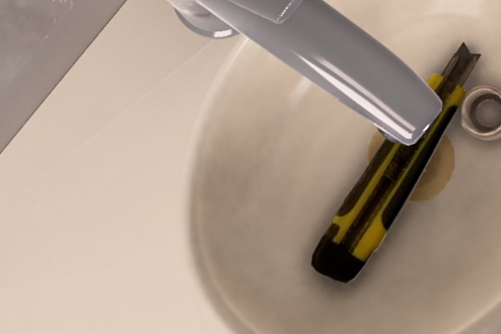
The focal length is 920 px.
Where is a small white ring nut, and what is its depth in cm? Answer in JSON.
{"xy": [467, 106], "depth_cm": 59.5}
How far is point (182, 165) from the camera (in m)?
0.51
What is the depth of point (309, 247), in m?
0.59
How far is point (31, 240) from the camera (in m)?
0.50
